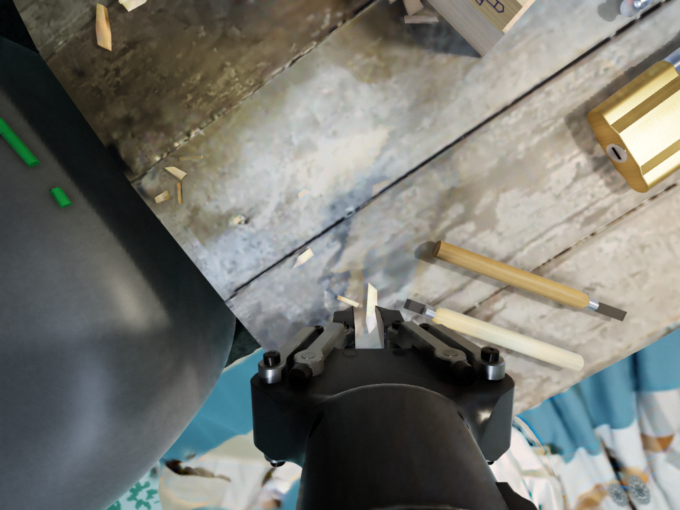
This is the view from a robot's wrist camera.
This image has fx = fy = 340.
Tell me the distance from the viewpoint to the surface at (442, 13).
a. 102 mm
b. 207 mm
b
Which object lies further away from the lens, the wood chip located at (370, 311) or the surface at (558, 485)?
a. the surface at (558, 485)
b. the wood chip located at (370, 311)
a
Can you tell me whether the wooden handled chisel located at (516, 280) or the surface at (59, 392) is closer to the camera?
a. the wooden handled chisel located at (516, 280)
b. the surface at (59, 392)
a
